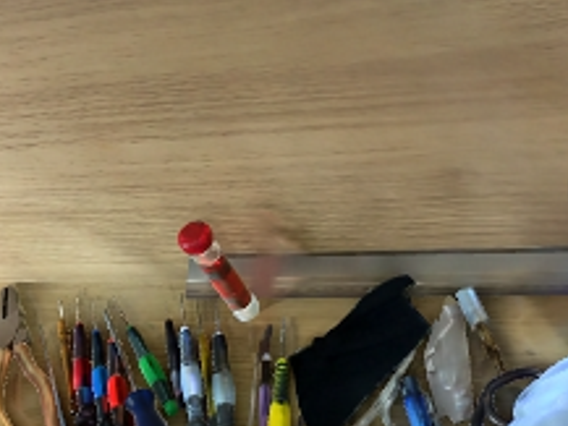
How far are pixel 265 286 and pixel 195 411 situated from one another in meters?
0.111

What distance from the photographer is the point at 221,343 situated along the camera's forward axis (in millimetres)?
647

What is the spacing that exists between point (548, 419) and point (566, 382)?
2.7 centimetres

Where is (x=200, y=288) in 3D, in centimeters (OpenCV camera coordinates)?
(-6.4, 5.9, 69.4)

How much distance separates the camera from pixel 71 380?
0.680 m

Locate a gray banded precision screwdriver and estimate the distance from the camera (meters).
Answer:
(223, 367), 0.631 meters

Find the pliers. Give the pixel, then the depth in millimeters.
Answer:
[9, 330], 734 millimeters

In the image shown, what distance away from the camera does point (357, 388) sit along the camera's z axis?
1.919ft

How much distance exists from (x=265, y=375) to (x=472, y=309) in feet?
0.493

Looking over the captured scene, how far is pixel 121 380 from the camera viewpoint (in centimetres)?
66.0

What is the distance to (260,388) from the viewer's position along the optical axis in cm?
61.4

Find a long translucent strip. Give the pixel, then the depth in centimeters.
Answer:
(307, 275), 65.4 centimeters

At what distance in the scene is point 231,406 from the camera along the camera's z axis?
0.609 meters

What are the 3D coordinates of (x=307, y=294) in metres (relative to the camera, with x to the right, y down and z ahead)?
(0.018, 0.060, 0.658)

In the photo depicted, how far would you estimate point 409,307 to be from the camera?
0.611m

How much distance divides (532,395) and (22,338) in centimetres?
41.8

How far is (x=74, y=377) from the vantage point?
673 mm

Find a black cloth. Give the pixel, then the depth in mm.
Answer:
(380,335), 602 mm
